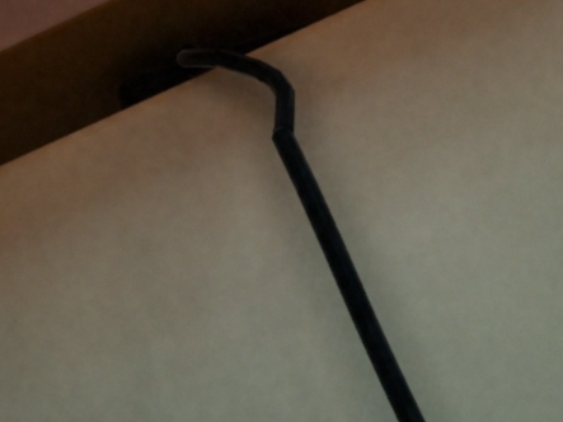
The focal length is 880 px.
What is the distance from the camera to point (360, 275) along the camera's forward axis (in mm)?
178

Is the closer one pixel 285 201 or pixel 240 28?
pixel 285 201

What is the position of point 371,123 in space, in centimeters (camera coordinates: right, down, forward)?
(1.9, -1.8, 18.7)

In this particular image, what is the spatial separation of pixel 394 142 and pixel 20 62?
89 millimetres

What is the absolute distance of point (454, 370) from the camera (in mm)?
172

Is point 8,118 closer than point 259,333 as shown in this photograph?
No

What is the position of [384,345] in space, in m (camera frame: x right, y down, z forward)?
(0.017, 0.022, 0.143)

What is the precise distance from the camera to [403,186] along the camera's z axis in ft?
0.60

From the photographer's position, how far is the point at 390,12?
19.3cm

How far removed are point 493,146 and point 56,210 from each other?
0.303 ft

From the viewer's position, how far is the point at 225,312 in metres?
0.18

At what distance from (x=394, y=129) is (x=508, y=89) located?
2.6 cm

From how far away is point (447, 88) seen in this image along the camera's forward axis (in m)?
0.19

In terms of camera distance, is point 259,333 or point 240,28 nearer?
point 259,333

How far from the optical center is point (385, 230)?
18.0 centimetres

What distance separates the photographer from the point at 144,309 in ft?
0.59

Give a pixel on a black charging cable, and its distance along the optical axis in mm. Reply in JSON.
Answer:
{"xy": [304, 186], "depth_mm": 150}

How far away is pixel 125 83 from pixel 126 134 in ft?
0.12
